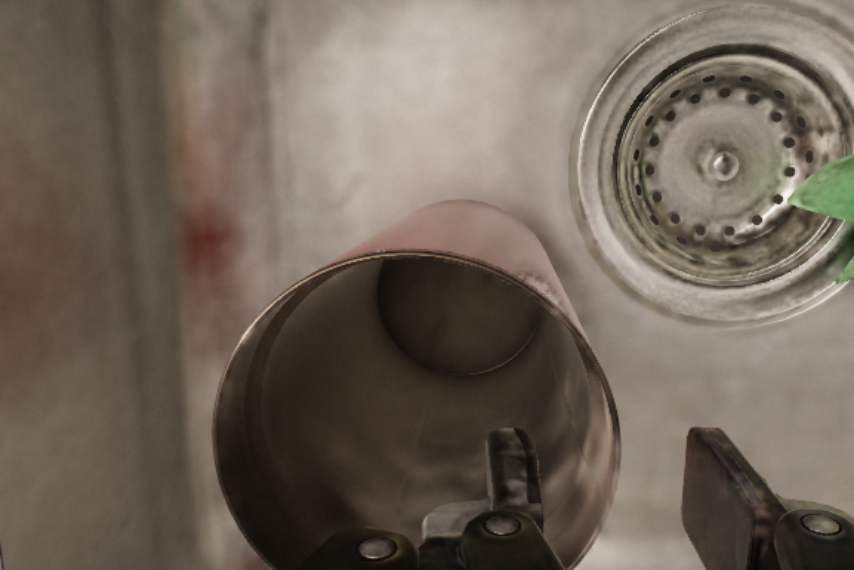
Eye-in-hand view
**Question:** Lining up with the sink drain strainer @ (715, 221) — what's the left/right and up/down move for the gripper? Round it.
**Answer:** Right: 3 inches, then up: 1 inch.

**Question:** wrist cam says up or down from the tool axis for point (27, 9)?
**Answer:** Up.

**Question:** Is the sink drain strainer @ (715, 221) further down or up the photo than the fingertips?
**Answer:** In the photo, the sink drain strainer @ (715, 221) appears further up.

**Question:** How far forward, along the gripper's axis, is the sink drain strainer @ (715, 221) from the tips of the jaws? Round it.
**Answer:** Around 7 inches.

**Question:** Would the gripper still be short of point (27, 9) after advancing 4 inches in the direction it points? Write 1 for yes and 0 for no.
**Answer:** 0

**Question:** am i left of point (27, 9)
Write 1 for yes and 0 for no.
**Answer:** 0

